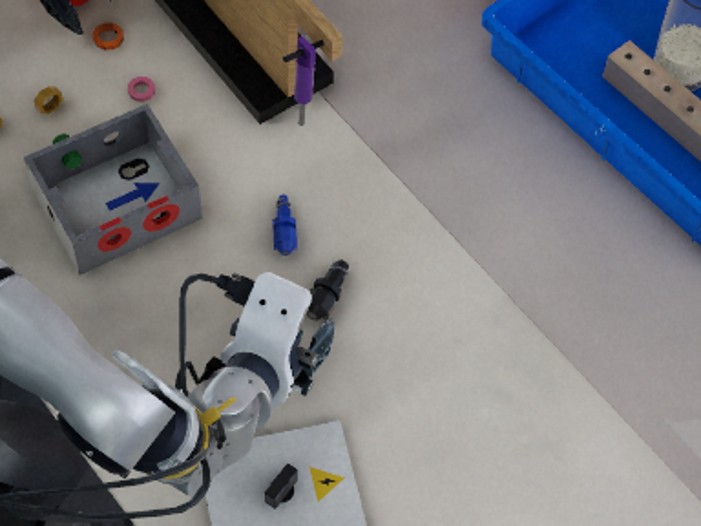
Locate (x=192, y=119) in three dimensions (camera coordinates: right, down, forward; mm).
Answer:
(-157, -142, 1528)

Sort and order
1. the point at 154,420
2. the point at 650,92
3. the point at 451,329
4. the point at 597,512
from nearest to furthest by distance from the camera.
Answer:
1. the point at 154,420
2. the point at 597,512
3. the point at 451,329
4. the point at 650,92

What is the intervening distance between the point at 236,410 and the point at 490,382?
0.268 metres

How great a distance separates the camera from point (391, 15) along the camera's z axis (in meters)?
1.603

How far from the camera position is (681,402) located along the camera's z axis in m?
1.388

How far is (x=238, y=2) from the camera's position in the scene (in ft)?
4.919

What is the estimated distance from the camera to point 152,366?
4.556ft

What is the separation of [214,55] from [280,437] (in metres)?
0.419

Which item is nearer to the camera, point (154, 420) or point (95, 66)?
point (154, 420)

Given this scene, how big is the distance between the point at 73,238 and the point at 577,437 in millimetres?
485

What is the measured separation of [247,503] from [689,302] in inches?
18.01

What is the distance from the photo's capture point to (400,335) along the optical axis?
55.60 inches

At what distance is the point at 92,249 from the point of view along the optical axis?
140.8 cm

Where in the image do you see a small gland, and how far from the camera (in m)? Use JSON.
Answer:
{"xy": [283, 220], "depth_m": 1.445}

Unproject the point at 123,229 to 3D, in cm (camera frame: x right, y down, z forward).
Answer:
(-20.8, -3.1, 140.9)

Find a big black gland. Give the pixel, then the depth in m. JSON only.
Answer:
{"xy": [320, 294], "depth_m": 1.401}

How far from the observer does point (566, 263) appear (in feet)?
4.783

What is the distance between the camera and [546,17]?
5.256ft

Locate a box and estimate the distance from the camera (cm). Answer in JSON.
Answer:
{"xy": [72, 201], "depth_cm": 147.0}

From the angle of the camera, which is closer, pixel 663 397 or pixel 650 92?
pixel 663 397
